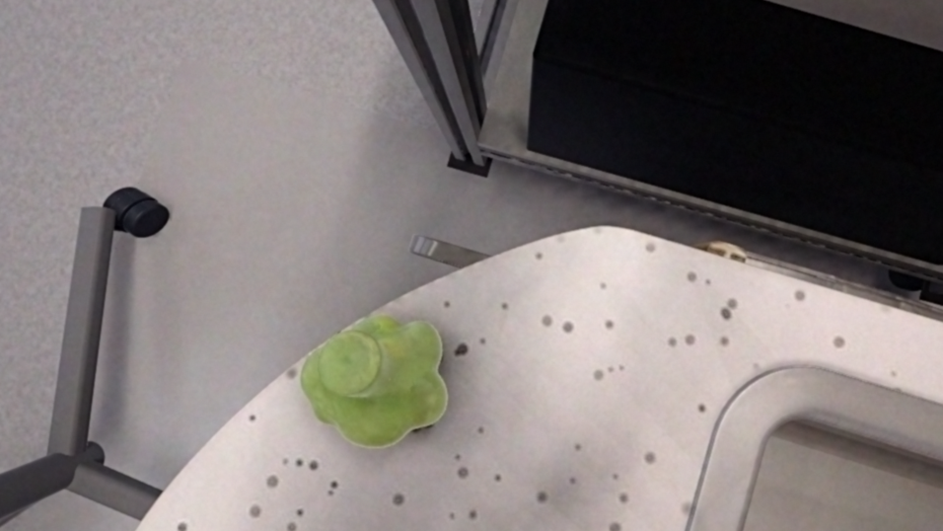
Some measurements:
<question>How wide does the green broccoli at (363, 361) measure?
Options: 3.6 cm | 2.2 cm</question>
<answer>3.6 cm</answer>
